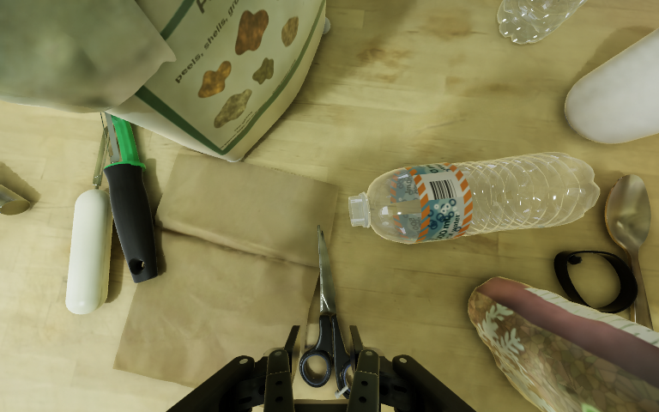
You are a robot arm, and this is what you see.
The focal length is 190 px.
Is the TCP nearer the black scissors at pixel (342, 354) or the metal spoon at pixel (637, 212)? The black scissors.
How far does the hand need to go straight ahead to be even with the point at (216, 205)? Approximately 1.6 cm.
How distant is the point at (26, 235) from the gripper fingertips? Approximately 31.1 cm.
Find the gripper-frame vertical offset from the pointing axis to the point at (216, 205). 11.2 cm up.
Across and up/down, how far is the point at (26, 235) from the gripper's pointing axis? 29.9 cm to the left, then 8.3 cm up.
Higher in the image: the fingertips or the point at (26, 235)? The point at (26, 235).
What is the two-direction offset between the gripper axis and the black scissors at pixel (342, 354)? 1.5 cm to the right, then 2.2 cm down.
